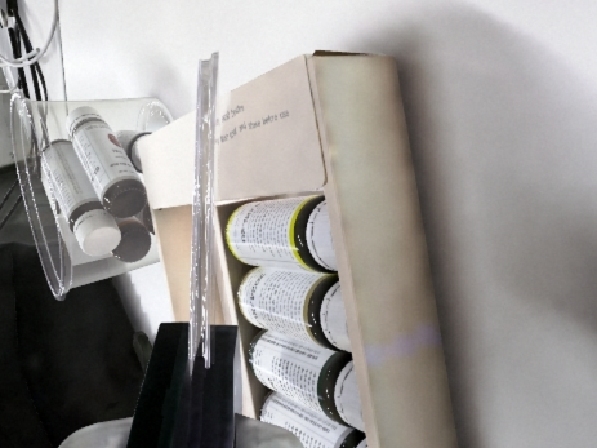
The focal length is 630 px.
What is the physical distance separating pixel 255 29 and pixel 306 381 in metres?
0.129

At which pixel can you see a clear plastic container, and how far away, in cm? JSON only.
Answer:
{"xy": [94, 181], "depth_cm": 30.9}

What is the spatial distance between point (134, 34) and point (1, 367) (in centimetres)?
30.4

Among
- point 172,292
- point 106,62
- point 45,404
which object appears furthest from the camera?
point 45,404

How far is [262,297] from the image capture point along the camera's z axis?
21.6cm

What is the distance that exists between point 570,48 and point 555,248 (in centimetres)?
4.1

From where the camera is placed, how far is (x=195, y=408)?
0.105 meters

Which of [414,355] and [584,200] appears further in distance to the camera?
[414,355]

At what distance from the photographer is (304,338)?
196 mm

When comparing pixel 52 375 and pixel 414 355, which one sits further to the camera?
pixel 52 375

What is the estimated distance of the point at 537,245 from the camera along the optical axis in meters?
0.140

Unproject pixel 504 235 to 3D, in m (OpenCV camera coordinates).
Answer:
(0.047, 0.003, 0.148)

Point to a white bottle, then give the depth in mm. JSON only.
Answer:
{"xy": [262, 222], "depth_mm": 205}

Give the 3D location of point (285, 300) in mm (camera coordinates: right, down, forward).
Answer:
(-4, 24, 200)

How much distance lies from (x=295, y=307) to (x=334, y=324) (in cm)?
2.1

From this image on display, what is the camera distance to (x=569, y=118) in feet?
0.416

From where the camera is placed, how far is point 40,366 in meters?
0.510

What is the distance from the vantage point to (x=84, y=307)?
55.7 centimetres

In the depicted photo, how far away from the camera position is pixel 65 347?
521mm
